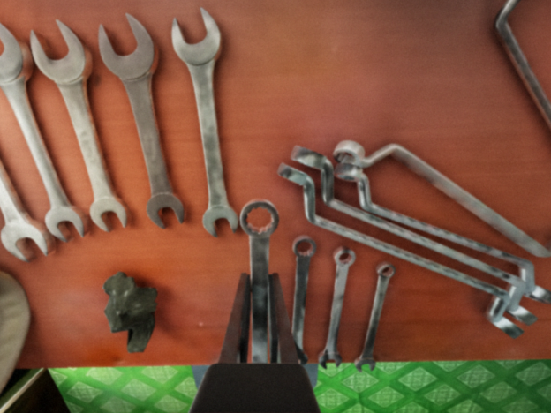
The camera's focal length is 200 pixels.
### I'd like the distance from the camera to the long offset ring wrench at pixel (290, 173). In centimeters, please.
13.6 centimeters.

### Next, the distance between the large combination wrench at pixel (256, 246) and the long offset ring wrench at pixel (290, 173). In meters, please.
0.054 meters.

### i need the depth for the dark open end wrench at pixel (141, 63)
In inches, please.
5.0 inches.

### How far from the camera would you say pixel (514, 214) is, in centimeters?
18.0 centimeters.

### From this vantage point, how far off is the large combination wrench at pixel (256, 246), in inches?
5.0 inches.

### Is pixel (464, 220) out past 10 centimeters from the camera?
Yes.

